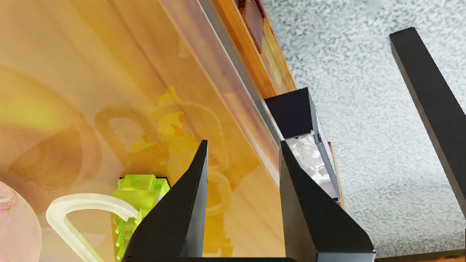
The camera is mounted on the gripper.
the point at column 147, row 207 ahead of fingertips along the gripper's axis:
0.09 metres
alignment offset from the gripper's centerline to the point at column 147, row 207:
0.09 metres left; 0.11 metres down
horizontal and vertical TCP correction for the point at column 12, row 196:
0.24 metres left; 0.13 metres down
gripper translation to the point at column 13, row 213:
0.23 metres left; 0.14 metres down; 0.11 metres forward
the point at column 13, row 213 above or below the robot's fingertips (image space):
below
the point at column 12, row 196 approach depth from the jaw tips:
0.12 metres
